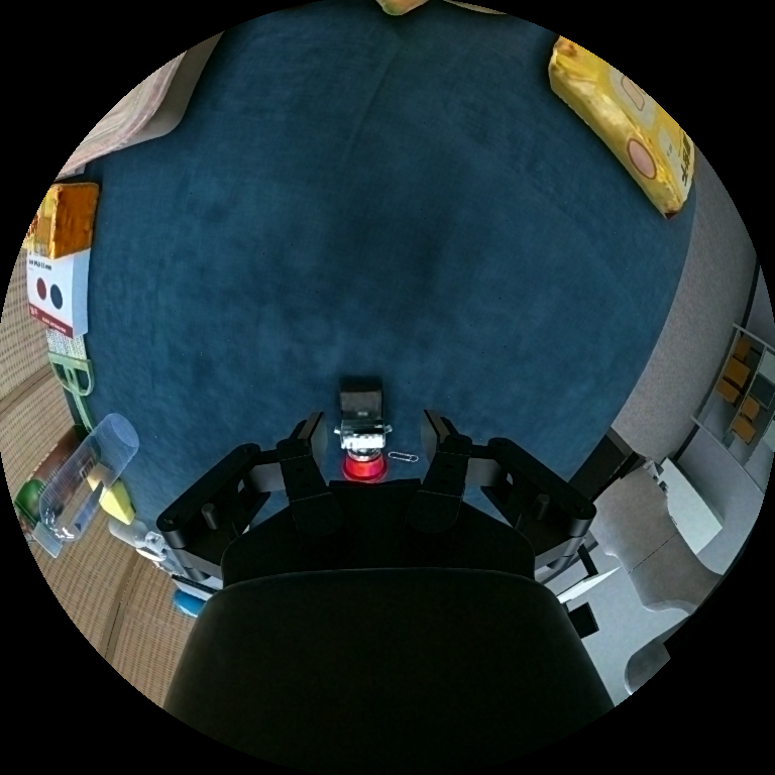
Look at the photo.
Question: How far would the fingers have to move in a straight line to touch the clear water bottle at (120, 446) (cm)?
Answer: 27.3

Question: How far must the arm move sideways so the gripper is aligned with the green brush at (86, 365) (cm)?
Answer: left 30.6

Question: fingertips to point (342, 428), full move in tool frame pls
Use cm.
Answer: left 2.3, down 1.6 and forward 3.6

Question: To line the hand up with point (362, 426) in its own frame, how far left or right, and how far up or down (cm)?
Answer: left 0.8 and down 1.5

